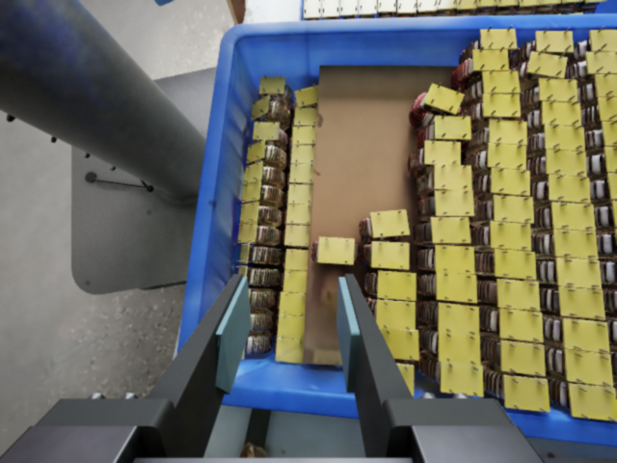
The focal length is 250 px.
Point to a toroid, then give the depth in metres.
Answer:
(593, 342), 0.151 metres

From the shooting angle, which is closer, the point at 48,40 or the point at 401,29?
the point at 401,29

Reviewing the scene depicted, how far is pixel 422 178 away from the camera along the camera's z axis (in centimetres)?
18.8

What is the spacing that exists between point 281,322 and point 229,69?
0.692 feet

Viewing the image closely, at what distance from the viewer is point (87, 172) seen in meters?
0.64

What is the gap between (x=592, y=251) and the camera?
15.9 cm

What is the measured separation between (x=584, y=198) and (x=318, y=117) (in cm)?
20.0

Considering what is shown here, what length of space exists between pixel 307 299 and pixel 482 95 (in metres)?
0.20

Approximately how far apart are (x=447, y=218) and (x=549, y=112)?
0.11 m

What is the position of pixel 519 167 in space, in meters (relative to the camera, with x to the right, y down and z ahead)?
(0.144, -0.044, 0.171)

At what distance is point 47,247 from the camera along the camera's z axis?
1.07 meters

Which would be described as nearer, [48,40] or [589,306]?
[589,306]

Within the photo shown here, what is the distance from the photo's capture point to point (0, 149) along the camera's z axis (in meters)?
1.18

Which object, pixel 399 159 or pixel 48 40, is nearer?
pixel 399 159

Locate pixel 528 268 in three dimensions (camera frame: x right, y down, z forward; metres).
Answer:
(0.141, 0.024, 0.160)

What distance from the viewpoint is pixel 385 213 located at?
0.17m

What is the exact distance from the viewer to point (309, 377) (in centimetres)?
17.9

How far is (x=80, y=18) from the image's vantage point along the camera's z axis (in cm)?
26.6
